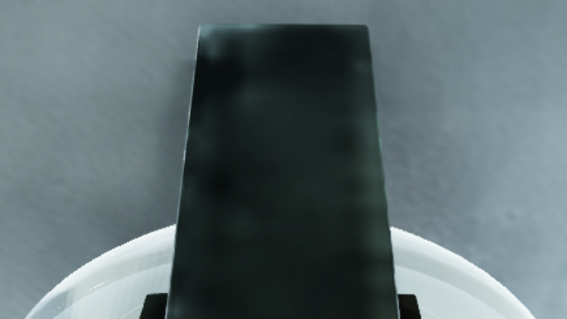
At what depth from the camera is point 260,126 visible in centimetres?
14.2

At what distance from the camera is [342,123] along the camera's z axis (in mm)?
143

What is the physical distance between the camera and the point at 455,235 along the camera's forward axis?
0.780 feet

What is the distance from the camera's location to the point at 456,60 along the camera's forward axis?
20.9 cm

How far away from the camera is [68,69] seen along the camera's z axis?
0.695 feet

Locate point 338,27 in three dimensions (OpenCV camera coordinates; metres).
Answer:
(0.008, -0.020, 0.162)

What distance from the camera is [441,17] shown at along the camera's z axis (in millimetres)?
203

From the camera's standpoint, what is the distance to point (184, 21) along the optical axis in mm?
205

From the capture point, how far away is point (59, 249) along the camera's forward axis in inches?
9.54

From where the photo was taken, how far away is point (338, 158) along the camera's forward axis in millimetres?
137

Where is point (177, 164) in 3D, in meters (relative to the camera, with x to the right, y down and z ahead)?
(-0.022, 0.001, 0.226)

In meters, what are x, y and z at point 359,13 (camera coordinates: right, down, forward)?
(0.014, -0.027, 0.203)
